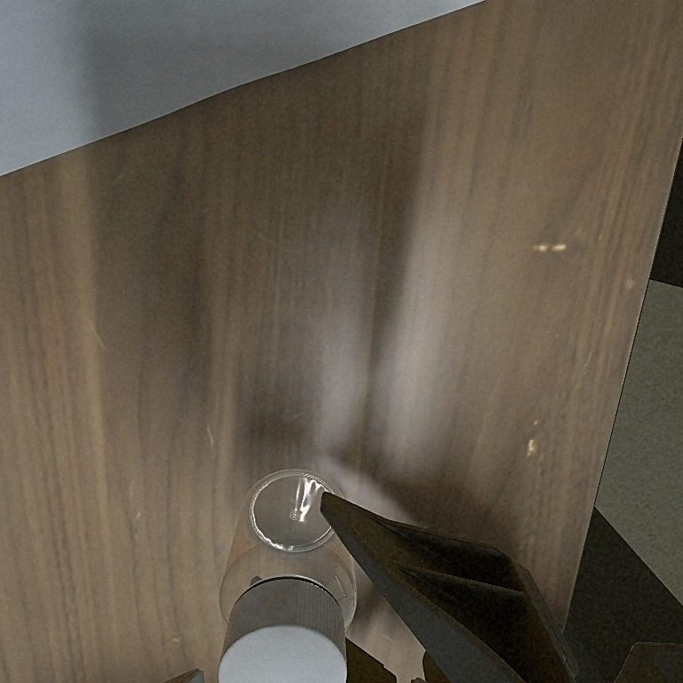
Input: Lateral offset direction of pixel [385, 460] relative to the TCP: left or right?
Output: For pixel [385, 460], it's right.
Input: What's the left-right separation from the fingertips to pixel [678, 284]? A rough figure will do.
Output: Roughly 11 in to the right.
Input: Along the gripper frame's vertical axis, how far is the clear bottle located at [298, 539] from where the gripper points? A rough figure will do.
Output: You'd move 1 in up.
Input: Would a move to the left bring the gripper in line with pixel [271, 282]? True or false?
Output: True.
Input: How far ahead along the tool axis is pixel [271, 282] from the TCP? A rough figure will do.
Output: It's 3 in.
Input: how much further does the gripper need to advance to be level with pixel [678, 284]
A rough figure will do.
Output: Around 11 in forward.
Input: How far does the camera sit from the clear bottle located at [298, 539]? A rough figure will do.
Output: 6 in, roughly.
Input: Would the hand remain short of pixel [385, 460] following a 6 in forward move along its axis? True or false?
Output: False.
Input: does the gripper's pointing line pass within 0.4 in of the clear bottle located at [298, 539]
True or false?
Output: False.
